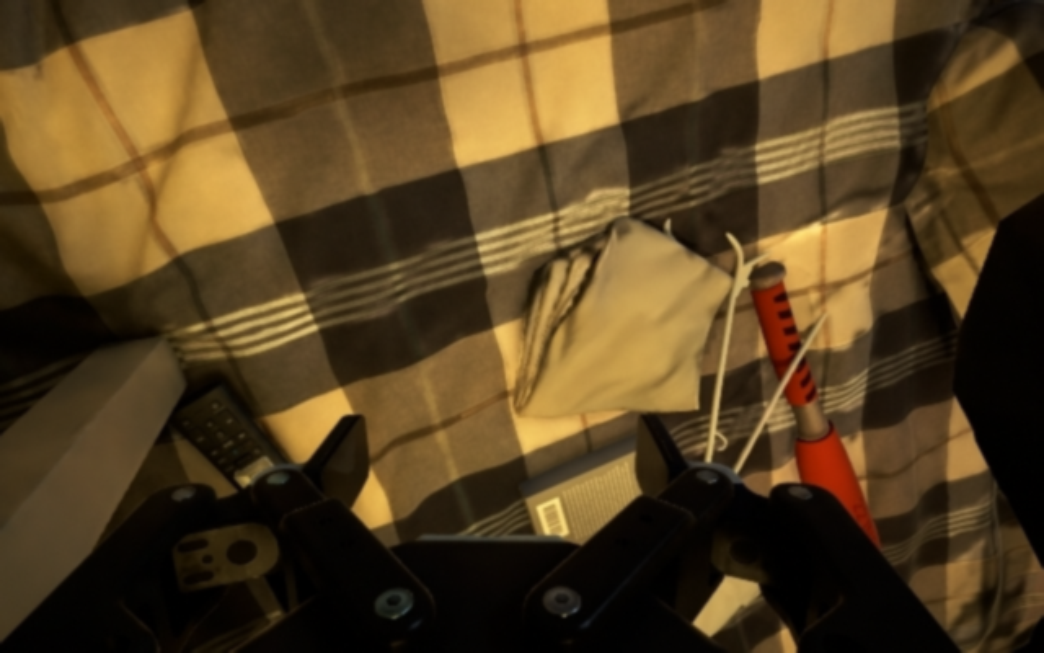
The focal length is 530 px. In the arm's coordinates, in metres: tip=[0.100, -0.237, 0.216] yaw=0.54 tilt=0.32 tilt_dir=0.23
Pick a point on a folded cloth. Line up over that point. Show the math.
Folded cloth: at (632, 340)
Spot straight below the gripper: (404, 246)
Error right in the picture ≈ 0.218 m
Error up in the picture ≈ -0.106 m
Picture right, in the arm's axes = (cos(yaw), sin(yaw)) = (cos(0.54), sin(0.54)) = (0.858, 0.514)
Picture up, in the arm's axes = (-sin(yaw), cos(yaw)) = (-0.514, 0.858)
Move = error right × picture right + error up × picture up = 0.218 × (0.858, 0.514) + (-0.106) × (-0.514, 0.858) = (0.242, 0.021) m
Goal = tip + move = (0.100, -0.237) + (0.242, 0.021) = (0.342, -0.216) m
Distance to move = √(0.242² + 0.021²) = 0.243 m
Lined up before moving (within 0.02 m)? 0.243 ≥ 0.02, so no
